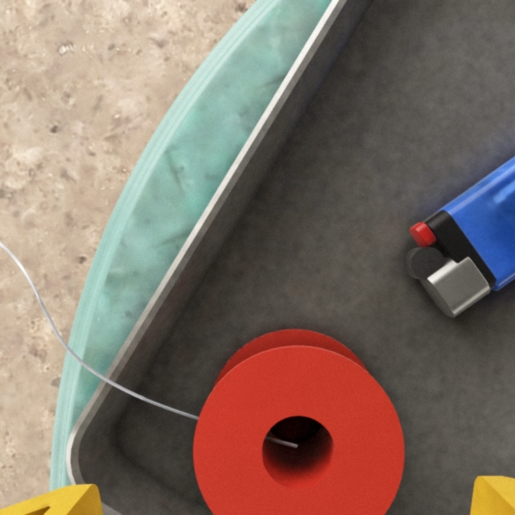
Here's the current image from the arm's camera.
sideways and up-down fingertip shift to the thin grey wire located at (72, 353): 5.1 cm left, 1.0 cm up
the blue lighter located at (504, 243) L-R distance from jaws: 5.5 cm right
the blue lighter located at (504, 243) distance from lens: 12.1 cm
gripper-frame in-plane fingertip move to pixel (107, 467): 4.5 cm left, 2.3 cm down
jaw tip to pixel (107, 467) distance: 5.9 cm
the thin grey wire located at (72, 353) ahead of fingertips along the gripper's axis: 3.3 cm
